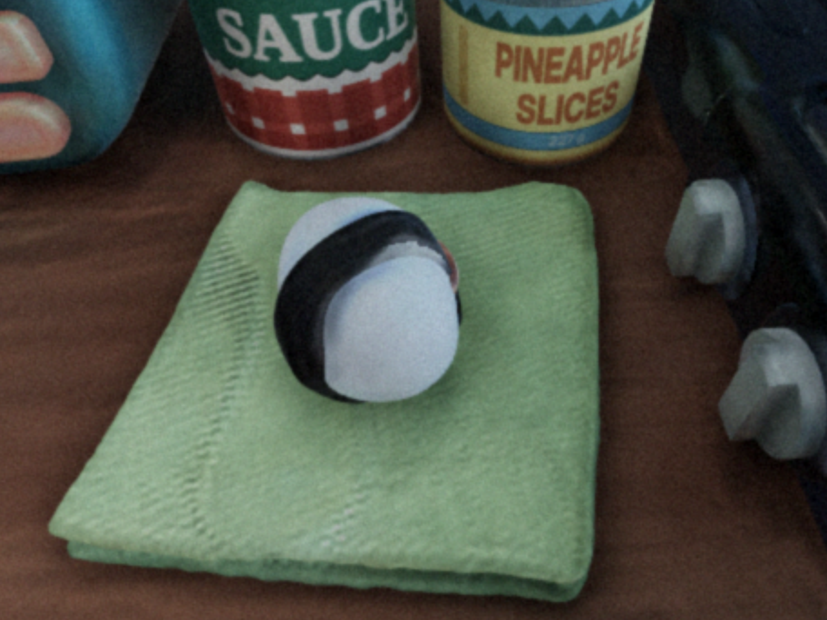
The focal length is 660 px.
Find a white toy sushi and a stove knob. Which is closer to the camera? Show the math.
White toy sushi: at (356, 310), depth ≈ 13.0 cm
Stove knob: at (702, 234), depth ≈ 17.1 cm
Compare the depths: 13.0 < 17.1
Closer: white toy sushi
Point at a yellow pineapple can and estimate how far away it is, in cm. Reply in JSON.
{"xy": [539, 40], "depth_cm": 18.3}
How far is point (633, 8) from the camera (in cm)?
18.7
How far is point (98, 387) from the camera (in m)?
0.16
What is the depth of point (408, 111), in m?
0.23
